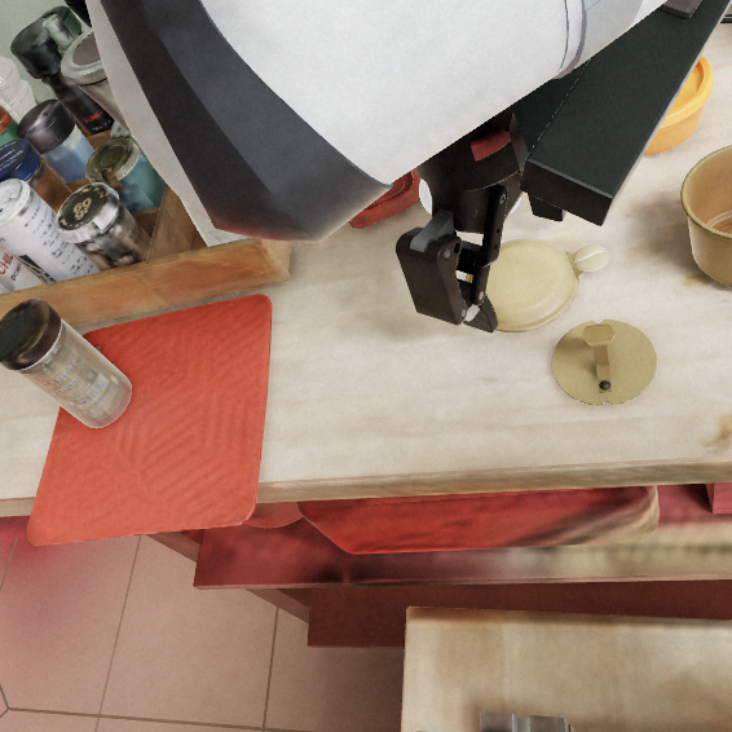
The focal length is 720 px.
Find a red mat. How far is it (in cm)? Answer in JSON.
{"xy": [183, 395], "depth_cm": 54.2}
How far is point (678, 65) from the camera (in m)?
0.288
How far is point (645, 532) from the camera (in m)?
0.699
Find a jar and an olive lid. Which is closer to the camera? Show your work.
Jar: pixel (105, 401), depth ≈ 53.9 cm
Olive lid: pixel (591, 358), depth ≈ 43.1 cm
Comparison: 43.1 < 53.9
Closer to the camera: olive lid
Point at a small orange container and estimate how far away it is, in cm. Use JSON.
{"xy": [689, 127], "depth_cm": 48.1}
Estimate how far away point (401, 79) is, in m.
0.176
